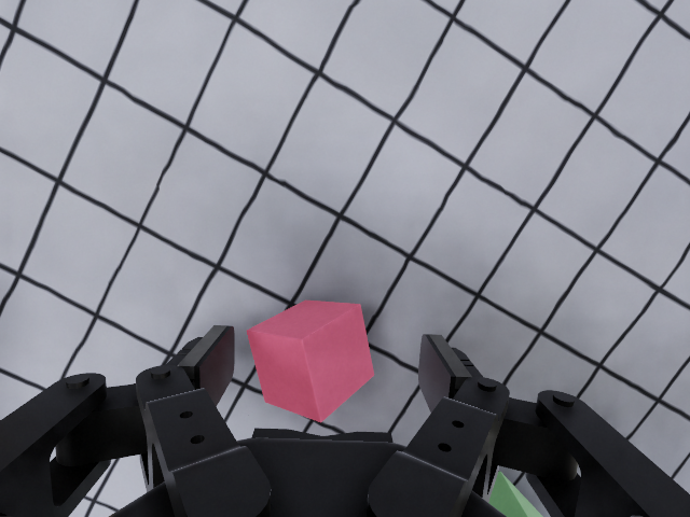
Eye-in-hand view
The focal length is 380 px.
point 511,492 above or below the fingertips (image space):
Below.
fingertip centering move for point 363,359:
Right by 1.5 centimeters, down by 0.7 centimeters.
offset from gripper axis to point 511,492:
Right by 9.0 centimeters, down by 8.5 centimeters.
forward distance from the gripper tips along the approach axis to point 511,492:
1.9 centimeters.
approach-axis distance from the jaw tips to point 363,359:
0.6 centimeters.
